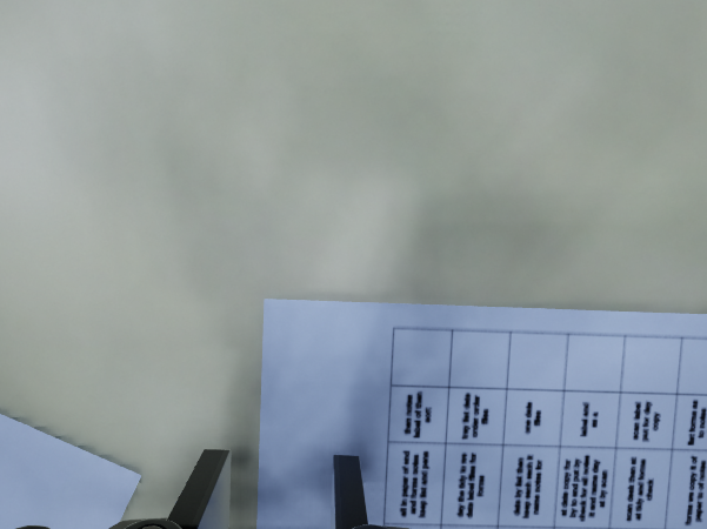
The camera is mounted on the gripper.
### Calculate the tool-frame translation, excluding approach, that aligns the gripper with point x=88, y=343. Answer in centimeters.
5.3 centimeters left / 3.5 centimeters up

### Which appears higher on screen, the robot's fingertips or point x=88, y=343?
point x=88, y=343

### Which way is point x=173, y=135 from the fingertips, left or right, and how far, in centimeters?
2.9 centimeters left

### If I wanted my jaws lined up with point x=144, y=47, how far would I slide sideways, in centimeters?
3.6 centimeters left

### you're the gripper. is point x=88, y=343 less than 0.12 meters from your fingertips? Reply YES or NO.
YES

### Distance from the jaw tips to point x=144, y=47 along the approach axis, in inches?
0.4 inches

